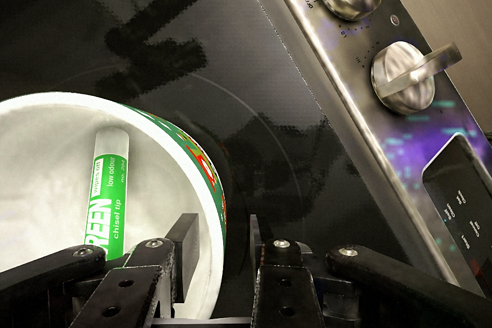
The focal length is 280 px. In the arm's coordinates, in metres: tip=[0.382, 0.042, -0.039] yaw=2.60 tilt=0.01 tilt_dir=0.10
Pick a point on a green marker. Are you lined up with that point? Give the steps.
Green marker: pixel (104, 181)
Spot straight below the gripper: (226, 229)
Offset right in the image ≈ -0.062 m
Offset up in the image ≈ 0.023 m
Image right, in the arm's axes = (cos(yaw), sin(yaw)) = (cos(2.60), sin(2.60)) = (-0.857, 0.516)
Image up, in the arm's axes = (-sin(yaw), cos(yaw)) = (-0.516, -0.857)
Move = offset right * image right + offset up * image up = -0.062 * (-0.857, 0.516) + 0.023 * (-0.516, -0.857) = (0.041, -0.052) m
Target = tip + move = (0.382, 0.042) + (0.041, -0.052) = (0.423, -0.010) m
Distance to move = sqrt(0.041^2 + (-0.052)^2) = 0.066 m
Lined up (within 0.02 m)? 0.066 >= 0.02, so no
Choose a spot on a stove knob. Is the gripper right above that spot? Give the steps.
Stove knob: pixel (402, 64)
Spot straight below the gripper: (226, 229)
Offset right in the image ≈ 0.116 m
Offset up in the image ≈ 0.093 m
Image right, in the arm's axes = (cos(yaw), sin(yaw)) = (cos(2.60), sin(2.60)) = (-0.857, 0.516)
Image up, in the arm's axes = (-sin(yaw), cos(yaw)) = (-0.516, -0.857)
Move = offset right * image right + offset up * image up = 0.116 * (-0.857, 0.516) + 0.093 * (-0.516, -0.857) = (-0.147, -0.020) m
Target = tip + move = (0.382, 0.042) + (-0.147, -0.020) = (0.235, 0.022) m
Distance to move = sqrt((-0.147)^2 + (-0.020)^2) = 0.148 m
Lined up (within 0.02 m)? 0.148 >= 0.02, so no
